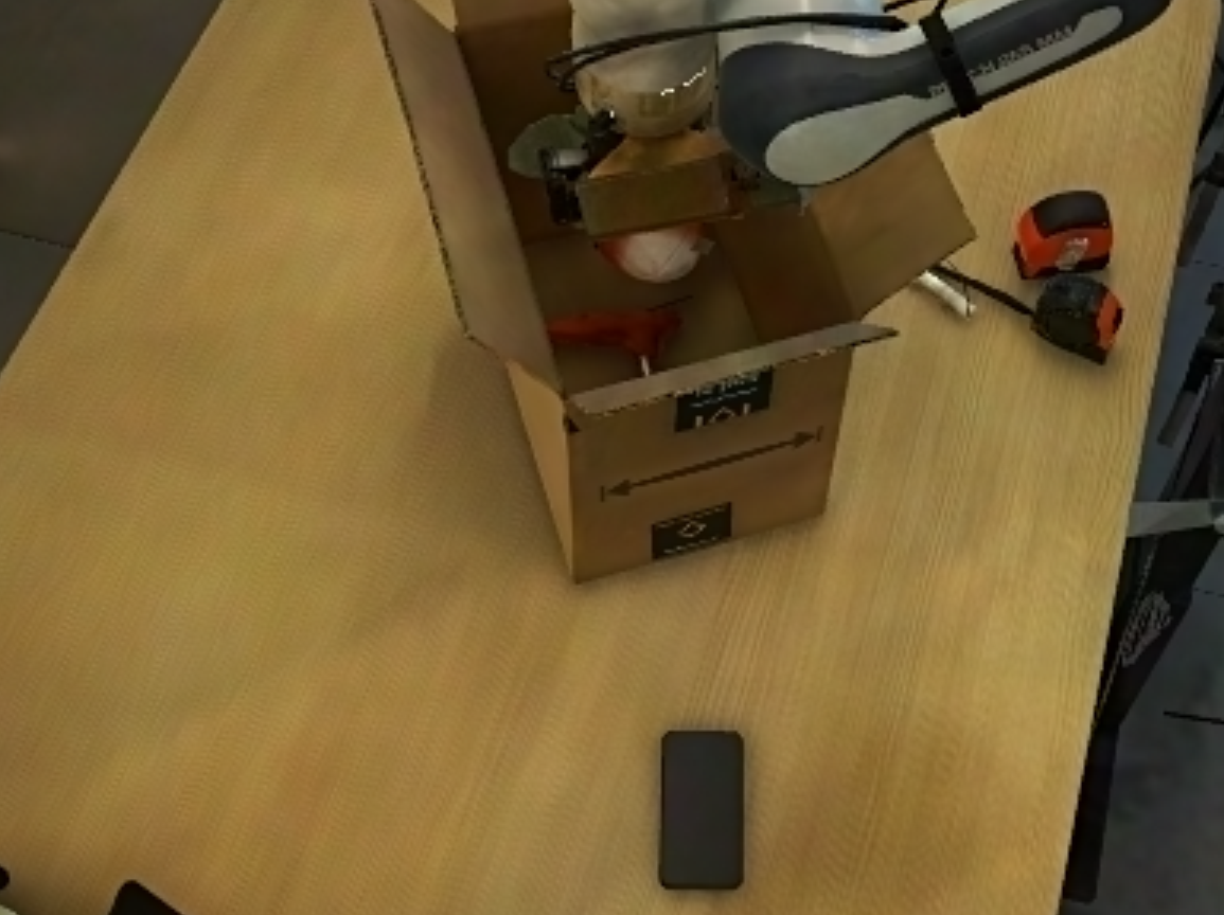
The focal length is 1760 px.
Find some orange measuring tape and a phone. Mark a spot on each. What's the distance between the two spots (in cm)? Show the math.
Orange measuring tape: at (1053, 230), depth ~ 148.3 cm
Phone: at (707, 802), depth ~ 126.8 cm
Offset in the image plane ~ 52.7 cm
Depth offset = 148.3 - 126.8 = 21.5 cm
Straight-line distance = sqrt(offset in the image plane**2 + depth offset**2) = sqrt(52.7**2 + 21.5**2) = 56.9 cm
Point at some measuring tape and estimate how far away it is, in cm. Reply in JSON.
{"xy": [1082, 328], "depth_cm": 147.1}
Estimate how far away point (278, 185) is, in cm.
152.9
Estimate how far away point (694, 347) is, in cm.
147.3
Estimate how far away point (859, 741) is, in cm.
131.3
